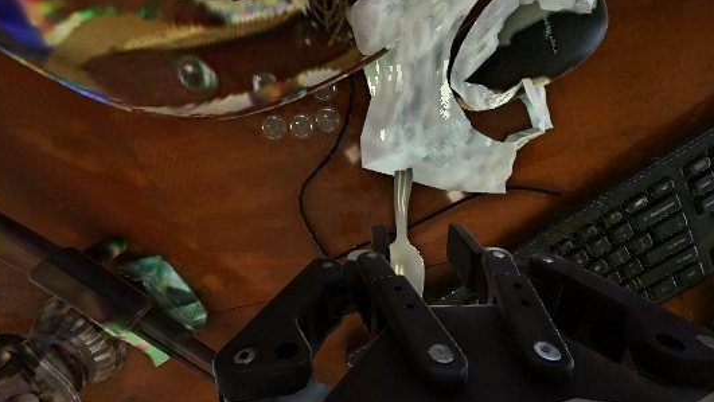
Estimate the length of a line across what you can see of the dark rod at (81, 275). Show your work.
Physical size ~ 5.2 cm
Endpoints: (65, 303), (104, 238)
Apparent size = sqrt((104 - 65)**2 + (303 - 238)**2) = 76 px
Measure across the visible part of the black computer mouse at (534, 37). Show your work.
Physical size ~ 4.8 cm
Endpoints: (528, 4), (543, 85)
Apparent size = sqrt((543 - 528)**2 + (85 - 4)**2) = 82 px
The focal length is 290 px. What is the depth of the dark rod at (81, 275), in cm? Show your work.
Distance = focal length * physical size / apparent size = 290 * 5.2 / 76 = 19.8 cm
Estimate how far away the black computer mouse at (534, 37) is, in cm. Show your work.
Distance = focal length * physical size / apparent size = 290 * 4.8 / 82 = 17.0 cm
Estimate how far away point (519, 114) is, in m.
0.218
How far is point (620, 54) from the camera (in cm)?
20.8
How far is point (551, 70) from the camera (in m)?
0.180
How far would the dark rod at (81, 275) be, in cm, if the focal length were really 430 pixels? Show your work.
Distance = focal length * physical size / apparent size = 430 * 5.2 / 76 = 29.4 cm
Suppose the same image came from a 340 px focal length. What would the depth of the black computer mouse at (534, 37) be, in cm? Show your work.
Distance = focal length * physical size / apparent size = 340 * 4.8 / 82 = 19.9 cm
